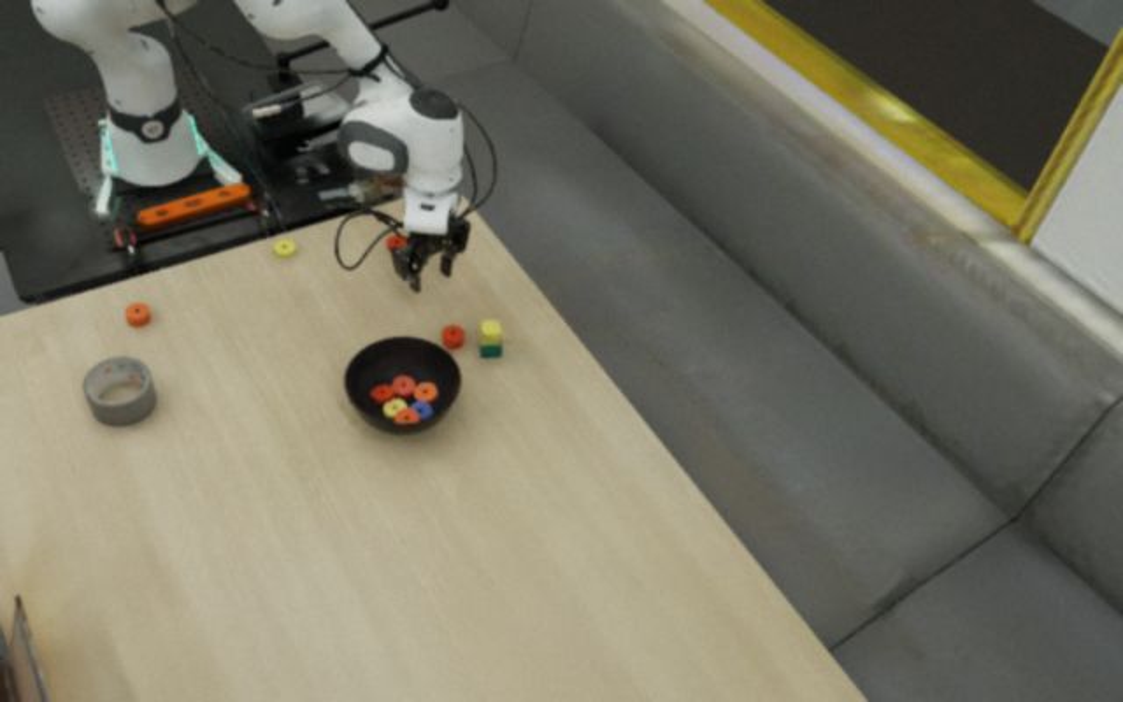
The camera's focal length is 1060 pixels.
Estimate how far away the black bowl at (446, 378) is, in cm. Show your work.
Actual span ≈ 17.0 cm
Edge pixels: (343, 386), (459, 386)
Apparent span = 459 - 343 = 116 px
Depth = focal length × actual span / apparent span = 1060 × 17.0 / 116 = 155.3 cm
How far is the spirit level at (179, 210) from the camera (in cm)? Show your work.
Actual span ≈ 19.3 cm
Edge pixels: (138, 222), (248, 190)
Apparent span = √((248 - 138)² + (222 - 190)²) = 115 px
Depth = focal length × actual span / apparent span = 1060 × 19.3 / 115 = 177.9 cm
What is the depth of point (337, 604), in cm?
139.0
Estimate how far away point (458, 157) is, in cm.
154.2
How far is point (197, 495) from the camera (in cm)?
147.9
